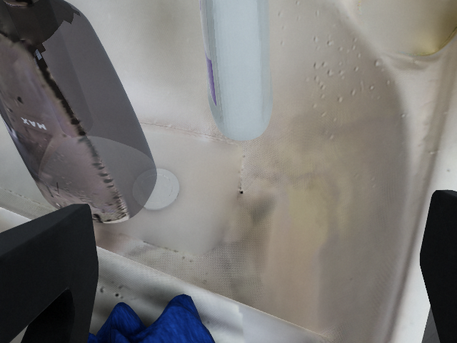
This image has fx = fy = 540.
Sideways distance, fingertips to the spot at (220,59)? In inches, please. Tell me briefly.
Something like 0.4 in left.

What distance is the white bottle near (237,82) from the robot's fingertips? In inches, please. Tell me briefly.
Around 8.4 in, I'd say.

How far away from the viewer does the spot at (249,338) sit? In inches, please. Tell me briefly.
Around 14.4 in.

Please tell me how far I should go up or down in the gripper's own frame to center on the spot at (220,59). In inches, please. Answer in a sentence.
It's 1.3 in down.

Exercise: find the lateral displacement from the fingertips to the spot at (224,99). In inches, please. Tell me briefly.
Something like 0.3 in left.

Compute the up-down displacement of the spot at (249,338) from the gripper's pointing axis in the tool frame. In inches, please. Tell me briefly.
Target offset 8.7 in down.

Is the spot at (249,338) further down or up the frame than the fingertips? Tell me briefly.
In the frame, the spot at (249,338) appears further down.

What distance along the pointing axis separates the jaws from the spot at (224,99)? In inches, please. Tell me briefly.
About 8.5 in.

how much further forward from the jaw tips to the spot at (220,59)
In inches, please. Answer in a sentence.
I'd say 8.1 in.

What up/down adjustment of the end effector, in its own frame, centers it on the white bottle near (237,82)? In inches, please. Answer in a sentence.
It's 1.8 in down in the gripper's frame.

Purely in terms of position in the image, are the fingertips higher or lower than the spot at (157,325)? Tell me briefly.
The fingertips are higher in the image.

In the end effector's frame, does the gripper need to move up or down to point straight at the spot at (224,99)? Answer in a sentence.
Move down.

